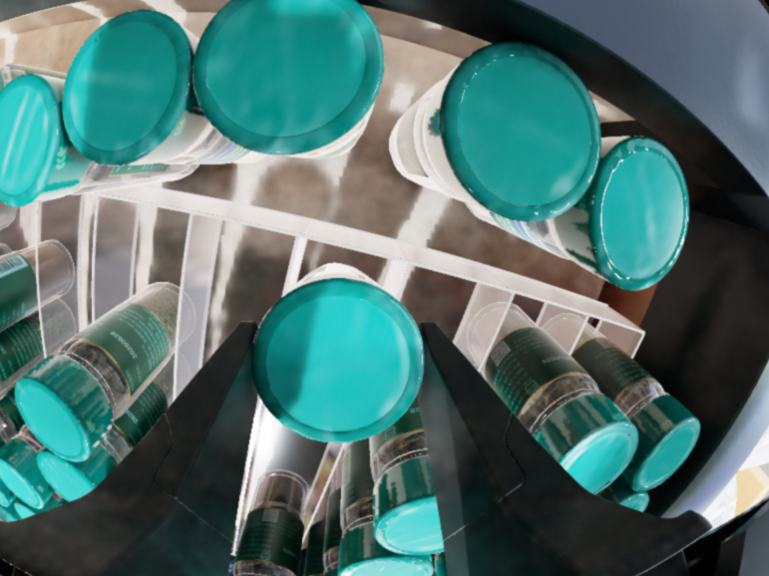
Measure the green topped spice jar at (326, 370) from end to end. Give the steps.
Actual size ≈ 4.1 cm
Edge pixels: (277, 420), (397, 300)
Size in the image = √((397 - 277)² + (420 - 300)²) = 170 px
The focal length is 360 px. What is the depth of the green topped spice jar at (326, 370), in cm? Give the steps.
Depth = focal length · actual size / size in the image = 360 · 4.1 / 170 = 8.7 cm
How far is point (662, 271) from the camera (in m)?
0.07
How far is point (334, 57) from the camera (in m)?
0.06
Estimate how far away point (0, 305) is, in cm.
13.6
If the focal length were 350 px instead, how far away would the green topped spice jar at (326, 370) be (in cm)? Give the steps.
Depth = focal length · actual size / size in the image = 350 · 4.1 / 170 = 8.4 cm
